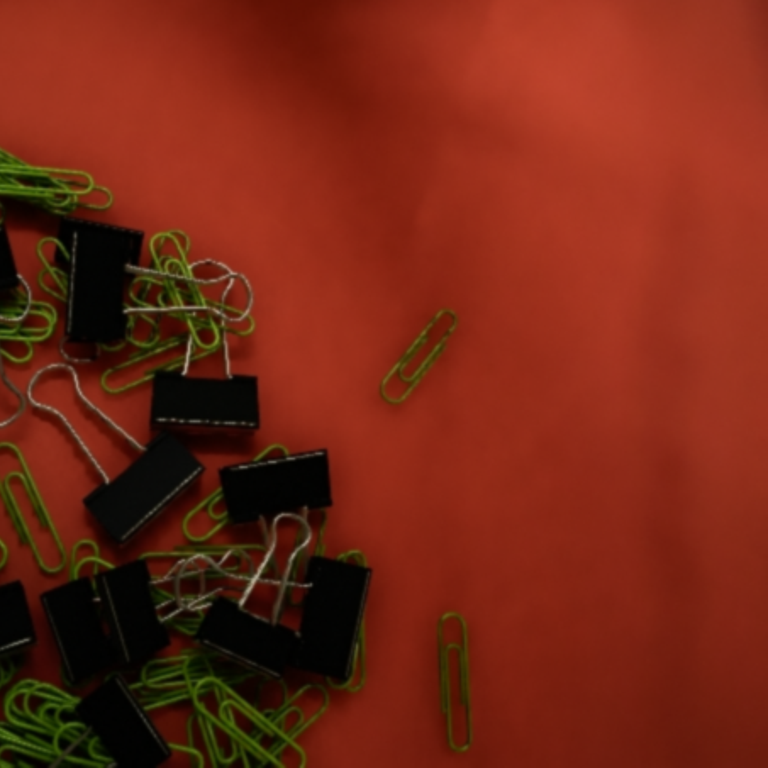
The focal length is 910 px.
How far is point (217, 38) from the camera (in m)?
0.247
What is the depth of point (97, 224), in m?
0.216
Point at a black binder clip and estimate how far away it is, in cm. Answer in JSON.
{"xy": [136, 604], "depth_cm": 19.4}
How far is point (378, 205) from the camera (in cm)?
24.7
